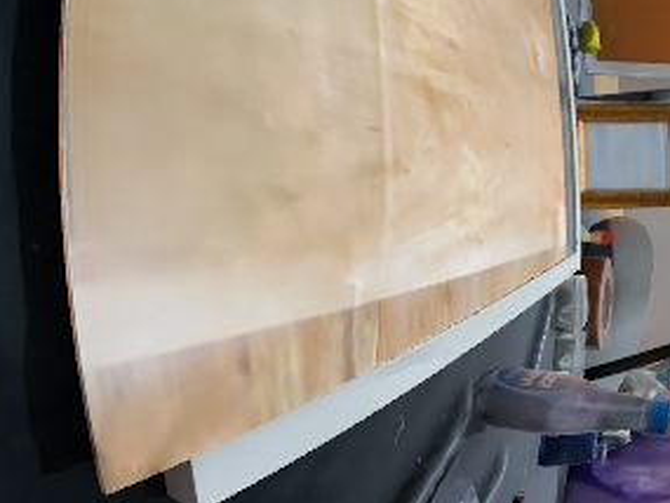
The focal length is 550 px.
Q1. I need to know: is the purplish bottle near (513,391) over 0.8 m from the camera? Write 1 for yes and 0 for no.
A1. 0

Q2. What distance is the point at (360,294) from the camera at?
A2. 0.26 m

Q3. Work out how far the point at (429,278) is from the point at (605,172).
A3. 0.49 m

Q4. Is the point at (429,278) farther from the camera than the point at (483,81), or is it the other way around?
A4. the point at (483,81)

Q5. Determine the additional camera distance of the point at (605,172) over the point at (297,247).
A5. 0.45 m

Q6. Distance of the point at (320,384) from the lens?
A6. 0.23 m

Q7. Estimate depth: the point at (266,323).
A7. 0.21 m

